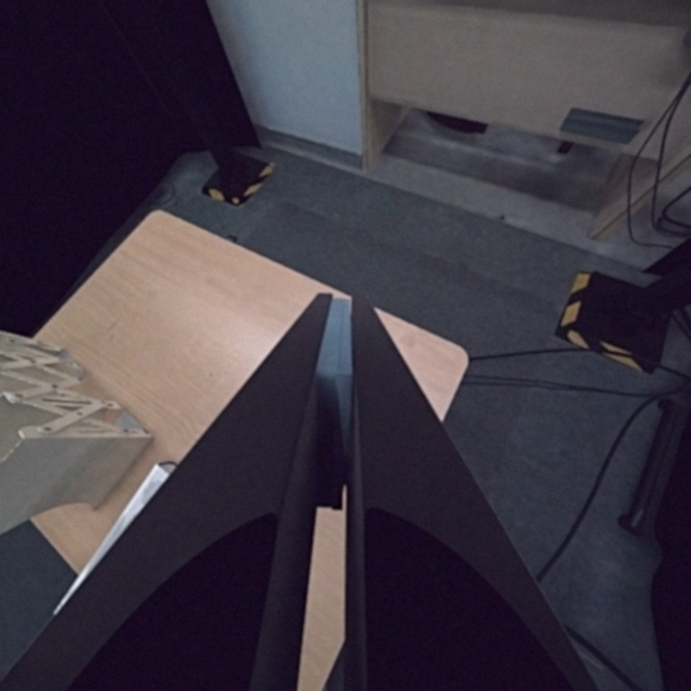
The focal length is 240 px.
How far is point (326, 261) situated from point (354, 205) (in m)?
0.38

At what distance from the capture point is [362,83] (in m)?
1.03

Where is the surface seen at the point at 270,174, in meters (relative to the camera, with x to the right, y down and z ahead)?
(-0.449, -1.023, 1.461)

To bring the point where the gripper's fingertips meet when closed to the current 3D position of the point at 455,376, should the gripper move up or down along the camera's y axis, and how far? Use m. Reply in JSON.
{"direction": "down", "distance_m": 0.051}

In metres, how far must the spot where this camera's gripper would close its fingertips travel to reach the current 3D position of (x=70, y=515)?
0.62

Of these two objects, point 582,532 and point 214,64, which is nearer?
point 582,532

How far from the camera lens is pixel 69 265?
4.049 ft

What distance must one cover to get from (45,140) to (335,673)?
2.10 m

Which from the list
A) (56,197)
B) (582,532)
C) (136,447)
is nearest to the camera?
(136,447)

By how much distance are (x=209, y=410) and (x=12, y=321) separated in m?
1.50

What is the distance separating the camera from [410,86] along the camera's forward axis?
0.98m

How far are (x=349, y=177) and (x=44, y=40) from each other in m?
1.28

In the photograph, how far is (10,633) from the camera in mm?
867

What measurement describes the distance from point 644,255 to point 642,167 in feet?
1.14

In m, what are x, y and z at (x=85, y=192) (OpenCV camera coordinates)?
(-1.277, -0.751, 1.202)

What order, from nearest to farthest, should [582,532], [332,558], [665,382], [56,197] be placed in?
1. [332,558]
2. [582,532]
3. [665,382]
4. [56,197]

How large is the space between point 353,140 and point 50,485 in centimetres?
163.3

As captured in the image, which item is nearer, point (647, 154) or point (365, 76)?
point (647, 154)

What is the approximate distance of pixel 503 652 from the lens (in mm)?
15

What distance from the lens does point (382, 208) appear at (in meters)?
1.28

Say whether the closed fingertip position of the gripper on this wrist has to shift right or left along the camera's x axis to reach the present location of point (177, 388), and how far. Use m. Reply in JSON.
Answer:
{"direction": "left", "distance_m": 0.309}

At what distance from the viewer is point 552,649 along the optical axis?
0.01 metres

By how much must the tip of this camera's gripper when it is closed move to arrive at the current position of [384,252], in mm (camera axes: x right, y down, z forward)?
(195, -458, 1126)

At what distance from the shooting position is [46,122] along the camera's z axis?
1.03 m

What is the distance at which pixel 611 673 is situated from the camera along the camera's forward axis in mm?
678

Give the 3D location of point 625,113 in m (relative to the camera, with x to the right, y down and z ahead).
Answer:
(0.884, -0.731, 0.771)

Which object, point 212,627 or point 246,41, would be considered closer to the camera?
point 212,627
